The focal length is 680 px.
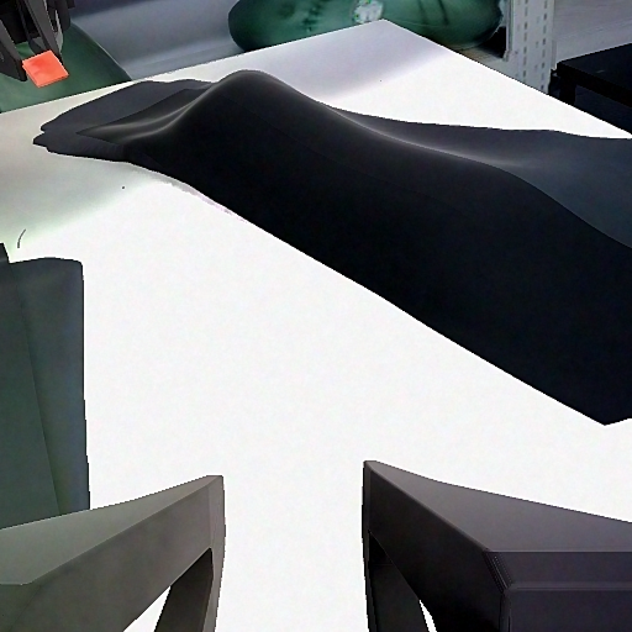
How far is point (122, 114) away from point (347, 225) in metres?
0.378

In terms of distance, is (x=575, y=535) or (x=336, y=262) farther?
(x=336, y=262)

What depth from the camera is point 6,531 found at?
66 mm

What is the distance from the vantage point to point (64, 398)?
0.329 m

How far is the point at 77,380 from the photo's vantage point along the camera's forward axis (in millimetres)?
343

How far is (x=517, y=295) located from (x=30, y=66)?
0.271 meters

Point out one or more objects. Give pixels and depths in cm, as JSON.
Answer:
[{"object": "red square block", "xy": [48, 63], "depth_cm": 34.3}, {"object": "black fabric panel", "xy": [395, 221], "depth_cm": 37.5}]

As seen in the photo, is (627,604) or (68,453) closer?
(627,604)

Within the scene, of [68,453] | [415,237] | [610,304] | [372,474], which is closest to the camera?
[372,474]

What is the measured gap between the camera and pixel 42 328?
0.374 metres

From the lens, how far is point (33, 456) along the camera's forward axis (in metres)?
0.297

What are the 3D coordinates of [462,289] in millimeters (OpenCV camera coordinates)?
(74, -14, 346)

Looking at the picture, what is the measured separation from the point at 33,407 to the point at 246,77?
33.3 cm

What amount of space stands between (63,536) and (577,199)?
37.9 cm

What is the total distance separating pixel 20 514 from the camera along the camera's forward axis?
10.70 inches

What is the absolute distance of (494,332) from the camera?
331 millimetres

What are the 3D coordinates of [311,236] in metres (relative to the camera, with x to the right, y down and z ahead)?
(-0.003, -0.049, 0.417)

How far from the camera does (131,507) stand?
0.081 meters
